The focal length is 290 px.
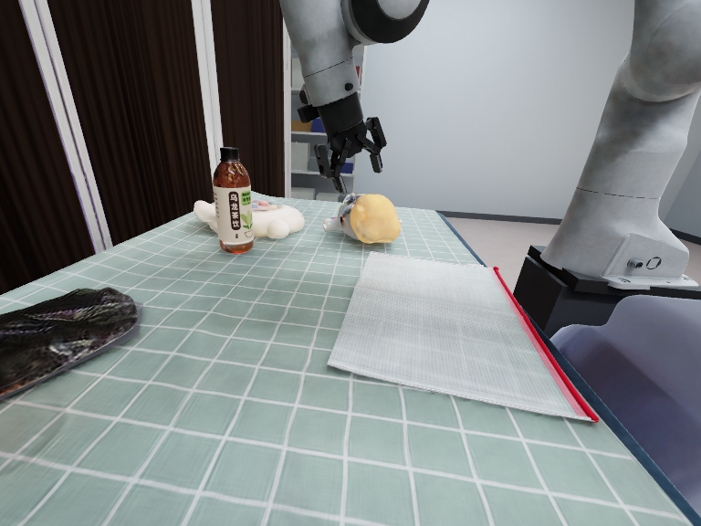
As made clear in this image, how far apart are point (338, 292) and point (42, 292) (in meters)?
0.394

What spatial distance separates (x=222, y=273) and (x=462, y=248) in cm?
50.5

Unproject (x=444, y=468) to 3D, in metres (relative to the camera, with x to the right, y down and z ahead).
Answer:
(0.068, 0.151, 0.224)

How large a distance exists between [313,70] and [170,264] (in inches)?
15.59

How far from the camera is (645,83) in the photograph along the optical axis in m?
0.431

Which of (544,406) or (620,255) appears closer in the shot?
(544,406)

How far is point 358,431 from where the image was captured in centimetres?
24.2

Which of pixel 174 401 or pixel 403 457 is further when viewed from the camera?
pixel 174 401

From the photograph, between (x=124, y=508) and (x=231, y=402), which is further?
(x=231, y=402)

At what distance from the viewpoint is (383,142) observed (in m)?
0.589

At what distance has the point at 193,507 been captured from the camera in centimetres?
18.1

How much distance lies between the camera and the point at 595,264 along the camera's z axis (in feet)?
1.747

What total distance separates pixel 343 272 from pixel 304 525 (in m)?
0.367

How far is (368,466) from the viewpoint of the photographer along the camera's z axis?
218 mm

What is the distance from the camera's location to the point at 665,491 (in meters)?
0.229

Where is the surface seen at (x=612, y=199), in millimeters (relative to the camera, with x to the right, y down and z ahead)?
(419, -103, 508)

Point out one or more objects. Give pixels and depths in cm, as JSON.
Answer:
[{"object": "brown tea bottle", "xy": [233, 203], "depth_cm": 50.6}, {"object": "mesh zipper bag", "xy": [450, 303], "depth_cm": 43.7}, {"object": "orange toy", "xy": [362, 226], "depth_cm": 59.7}]

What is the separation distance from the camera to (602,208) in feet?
1.698
